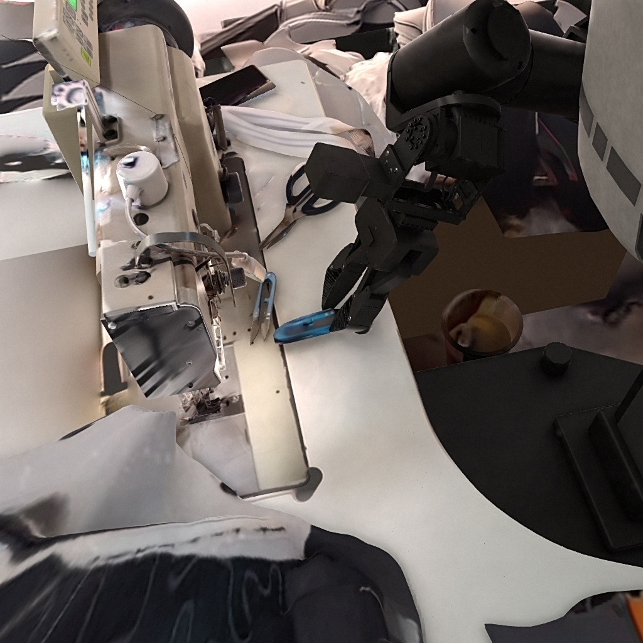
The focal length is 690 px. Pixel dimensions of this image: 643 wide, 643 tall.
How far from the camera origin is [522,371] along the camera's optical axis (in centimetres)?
135.4

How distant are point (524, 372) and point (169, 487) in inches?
34.34

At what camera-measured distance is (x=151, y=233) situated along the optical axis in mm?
616

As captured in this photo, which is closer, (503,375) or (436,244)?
(436,244)

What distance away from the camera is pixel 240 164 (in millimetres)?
998

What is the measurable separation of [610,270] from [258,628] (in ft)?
4.501

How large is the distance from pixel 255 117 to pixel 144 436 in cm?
57.7

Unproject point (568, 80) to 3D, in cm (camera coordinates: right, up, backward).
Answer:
(24.5, 23.9, -68.2)

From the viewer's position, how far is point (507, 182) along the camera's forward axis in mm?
1305

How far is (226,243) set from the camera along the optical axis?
91.4 cm

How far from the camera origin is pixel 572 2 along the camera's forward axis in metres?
1.588

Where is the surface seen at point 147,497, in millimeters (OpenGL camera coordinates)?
(-169, -170, -666)

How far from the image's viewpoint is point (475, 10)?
1.967ft

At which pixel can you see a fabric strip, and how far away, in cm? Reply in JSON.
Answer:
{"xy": [363, 142], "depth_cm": 106.7}

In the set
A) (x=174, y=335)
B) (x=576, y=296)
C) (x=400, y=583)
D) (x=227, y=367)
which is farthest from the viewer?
(x=576, y=296)

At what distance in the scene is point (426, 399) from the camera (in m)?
1.333

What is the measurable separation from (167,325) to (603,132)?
38.7cm

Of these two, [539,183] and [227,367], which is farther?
[539,183]
